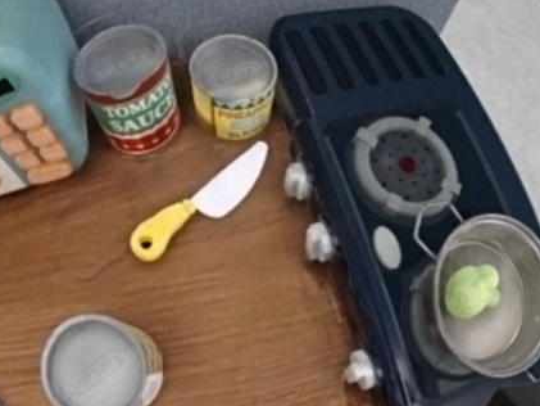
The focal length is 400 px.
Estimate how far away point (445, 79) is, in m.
0.297
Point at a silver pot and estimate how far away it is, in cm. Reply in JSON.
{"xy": [521, 265], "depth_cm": 22.5}
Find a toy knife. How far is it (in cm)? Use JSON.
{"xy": [171, 219], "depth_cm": 28.3}
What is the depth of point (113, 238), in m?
0.294
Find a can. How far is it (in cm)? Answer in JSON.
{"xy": [149, 347], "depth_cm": 23.9}
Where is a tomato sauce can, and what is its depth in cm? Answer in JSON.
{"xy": [131, 126], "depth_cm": 27.8}
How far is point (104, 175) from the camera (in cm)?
31.1
